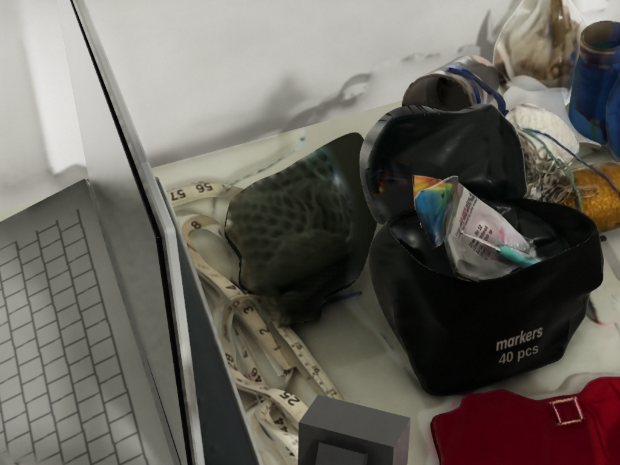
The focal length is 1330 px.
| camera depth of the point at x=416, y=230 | 39.5 inches. |
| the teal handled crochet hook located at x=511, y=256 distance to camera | 37.6 inches. |
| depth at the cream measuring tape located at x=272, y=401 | 39.0 inches. |
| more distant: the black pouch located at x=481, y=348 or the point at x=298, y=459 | The black pouch located at x=481, y=348. |
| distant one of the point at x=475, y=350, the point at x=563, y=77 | The point at x=563, y=77. |
